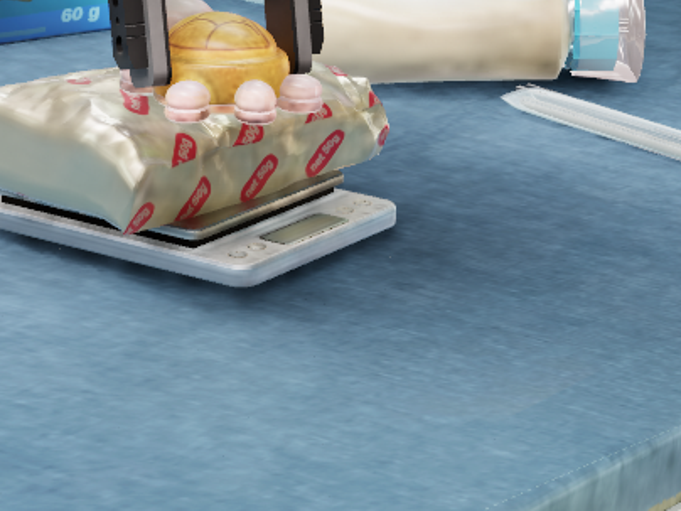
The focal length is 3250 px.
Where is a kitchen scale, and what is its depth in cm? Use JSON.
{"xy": [309, 228], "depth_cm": 119.9}
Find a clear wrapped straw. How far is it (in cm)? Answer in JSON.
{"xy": [629, 132], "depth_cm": 134.8}
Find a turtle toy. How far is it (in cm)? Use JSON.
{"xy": [206, 83], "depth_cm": 109.0}
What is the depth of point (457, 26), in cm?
142.1
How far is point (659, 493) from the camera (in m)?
1.041
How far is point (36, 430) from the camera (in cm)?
102.2
